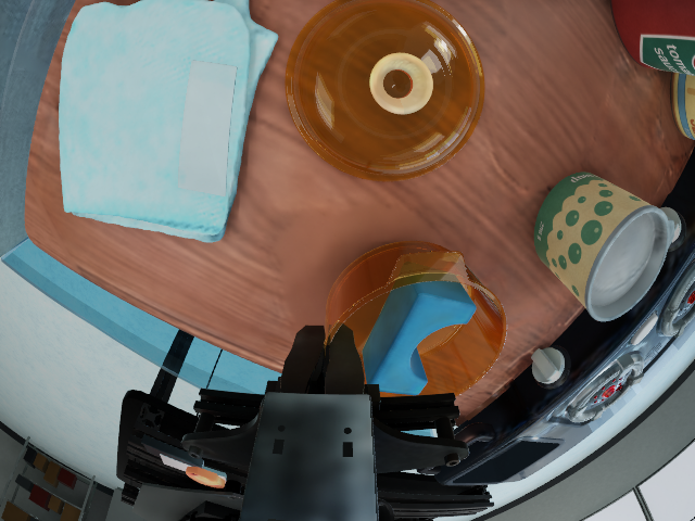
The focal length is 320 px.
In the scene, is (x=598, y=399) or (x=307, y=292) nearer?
(x=307, y=292)

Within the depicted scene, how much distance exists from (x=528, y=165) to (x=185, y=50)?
0.17 meters

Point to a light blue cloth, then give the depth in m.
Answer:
[178,117], 0.114 m

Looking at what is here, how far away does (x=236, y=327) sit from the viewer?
0.18m

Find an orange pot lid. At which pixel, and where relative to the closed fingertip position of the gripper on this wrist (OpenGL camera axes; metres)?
(424,78), offset (0.037, 0.104, 0.050)

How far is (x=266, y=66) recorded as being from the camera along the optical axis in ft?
0.37

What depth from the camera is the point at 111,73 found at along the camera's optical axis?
98 millimetres

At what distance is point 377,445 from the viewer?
0.08 metres

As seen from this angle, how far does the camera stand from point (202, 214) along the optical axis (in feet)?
0.45

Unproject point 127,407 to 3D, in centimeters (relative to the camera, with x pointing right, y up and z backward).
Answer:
(-19.5, -13.1, -21.1)

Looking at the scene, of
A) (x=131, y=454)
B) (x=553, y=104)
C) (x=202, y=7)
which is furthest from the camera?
(x=131, y=454)

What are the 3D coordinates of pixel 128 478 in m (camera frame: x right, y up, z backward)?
(-0.236, -0.235, -0.224)

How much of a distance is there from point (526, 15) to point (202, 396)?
0.737 feet

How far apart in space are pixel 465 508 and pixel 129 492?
0.46 m

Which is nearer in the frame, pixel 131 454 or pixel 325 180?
pixel 325 180

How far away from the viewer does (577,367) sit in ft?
0.60

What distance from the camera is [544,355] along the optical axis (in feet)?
0.67

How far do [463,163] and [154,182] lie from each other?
0.15 metres

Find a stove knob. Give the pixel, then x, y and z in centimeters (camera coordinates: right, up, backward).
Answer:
(554, 365), at (15.7, -8.0, -19.5)

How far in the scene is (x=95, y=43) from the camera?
88mm
